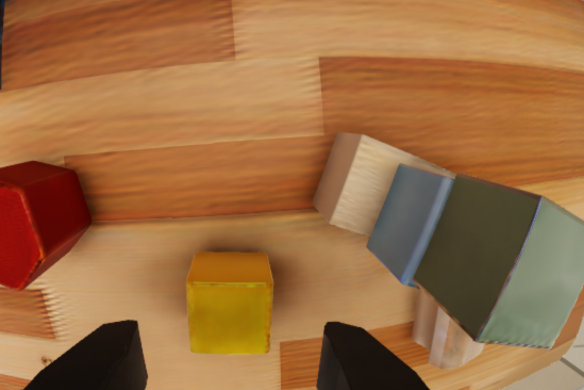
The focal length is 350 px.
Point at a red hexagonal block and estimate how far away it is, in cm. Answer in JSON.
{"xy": [30, 229], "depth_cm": 9.4}
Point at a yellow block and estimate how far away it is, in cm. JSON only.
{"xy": [244, 295], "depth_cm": 10.9}
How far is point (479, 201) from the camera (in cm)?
6.3
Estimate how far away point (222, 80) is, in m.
0.129
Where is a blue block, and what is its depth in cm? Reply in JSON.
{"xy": [412, 208], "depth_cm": 8.7}
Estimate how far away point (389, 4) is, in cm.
12.5
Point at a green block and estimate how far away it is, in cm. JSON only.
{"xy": [537, 272], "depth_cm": 4.8}
